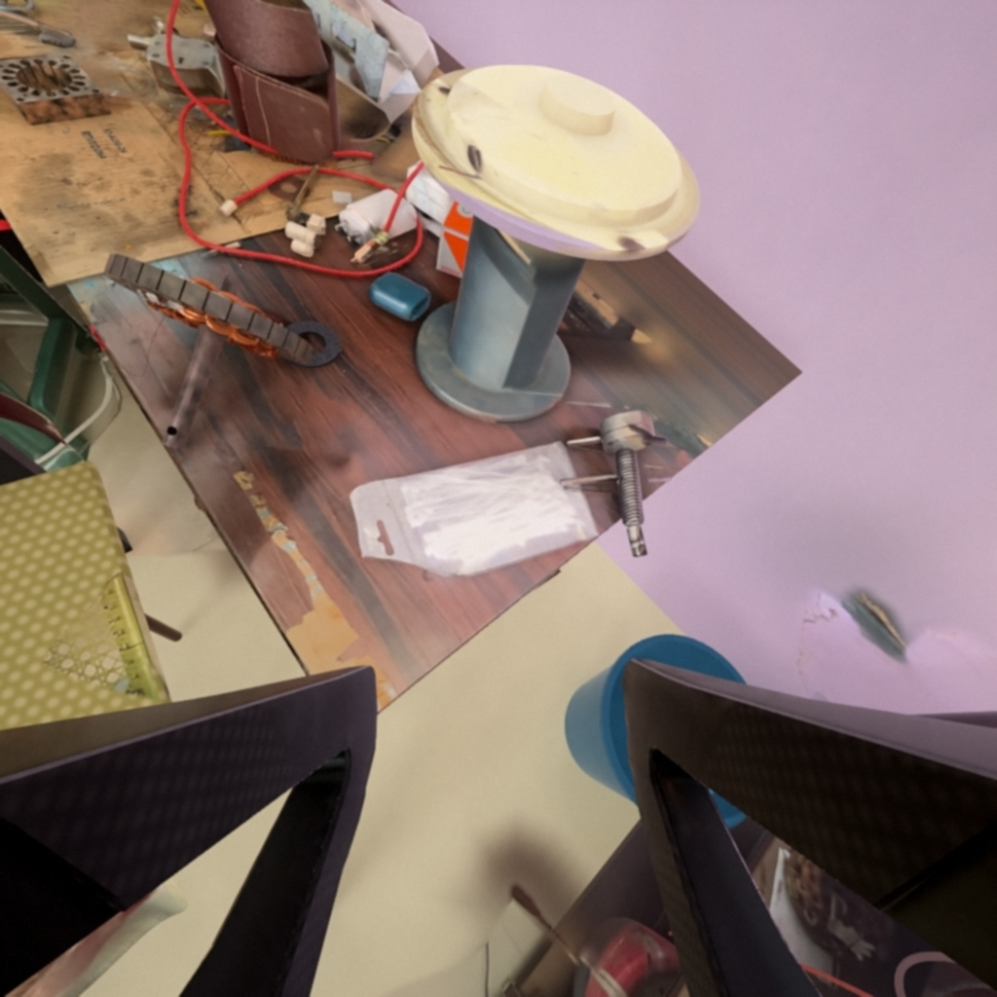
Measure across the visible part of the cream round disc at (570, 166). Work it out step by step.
True span: about 17.2 cm
Opposite edges: (414, 104), (697, 217)
Span in the image = sqrt((697 - 414)^2 + (217 - 104)^2) = 305 px
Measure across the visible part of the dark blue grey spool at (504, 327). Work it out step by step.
True span: about 13.0 cm
Opposite edges: (444, 304), (567, 353)
Span in the image = sqrt((567 - 444)^2 + (353 - 304)^2) = 132 px
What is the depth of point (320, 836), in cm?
5.8
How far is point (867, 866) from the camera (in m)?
0.03
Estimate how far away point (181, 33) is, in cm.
57.5
